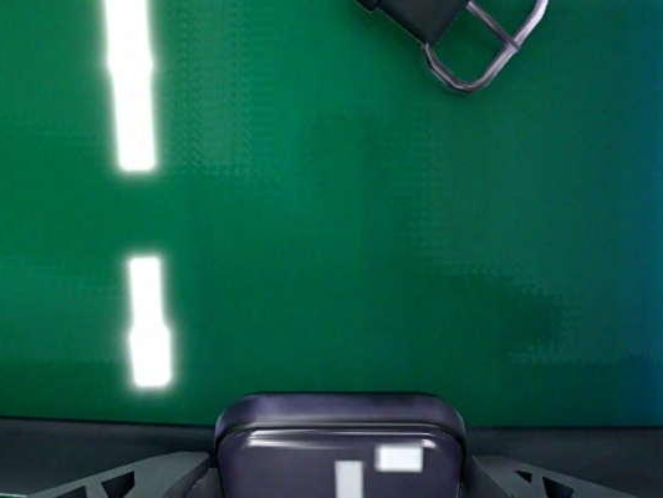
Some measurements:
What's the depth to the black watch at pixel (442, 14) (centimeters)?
11.9 centimeters
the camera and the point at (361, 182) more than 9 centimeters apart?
Yes
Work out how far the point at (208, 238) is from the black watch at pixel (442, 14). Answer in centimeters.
5.9 centimeters
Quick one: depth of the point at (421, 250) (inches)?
5.3 inches
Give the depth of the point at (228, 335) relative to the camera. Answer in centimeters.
13.6 centimeters
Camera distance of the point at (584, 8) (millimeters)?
127 millimeters
